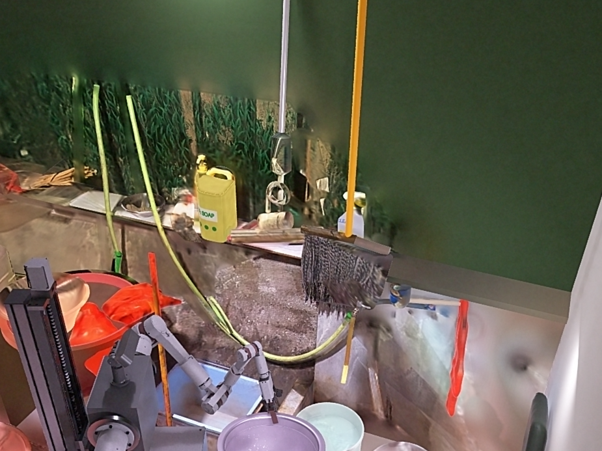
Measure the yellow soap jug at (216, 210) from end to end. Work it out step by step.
True size ≈ 31.4 cm
Edges: (215, 166), (218, 241)
Size in the image = √((218 − 215)² + (241 − 166)²) = 75 px
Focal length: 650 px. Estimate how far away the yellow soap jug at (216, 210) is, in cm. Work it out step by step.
Distance = focal length × true size / size in the image = 650 × 31.4 / 75 = 272.1 cm
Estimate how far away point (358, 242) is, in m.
2.553
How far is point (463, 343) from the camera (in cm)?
259.3
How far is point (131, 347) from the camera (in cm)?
215.1
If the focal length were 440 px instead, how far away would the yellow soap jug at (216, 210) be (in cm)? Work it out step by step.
Distance = focal length × true size / size in the image = 440 × 31.4 / 75 = 184.2 cm
